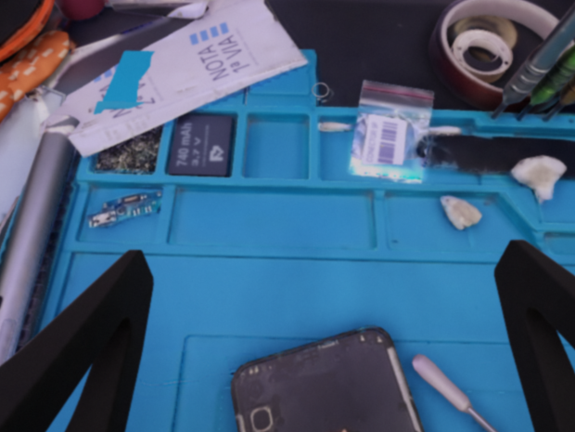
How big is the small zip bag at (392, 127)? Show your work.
Physical size ≈ 4.6 cm
Edges: (386, 164), (399, 85)
Apparent size = √((399 - 386)² + (164 - 85)²) = 80 px
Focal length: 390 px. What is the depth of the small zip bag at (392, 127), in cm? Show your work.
Depth = focal length · physical size / apparent size = 390 · 4.6 / 80 = 22.4 cm
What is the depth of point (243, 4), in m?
0.275
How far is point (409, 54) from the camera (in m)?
0.262
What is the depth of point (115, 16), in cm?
27.4
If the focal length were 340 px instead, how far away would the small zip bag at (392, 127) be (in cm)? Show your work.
Depth = focal length · physical size / apparent size = 340 · 4.6 / 80 = 19.5 cm
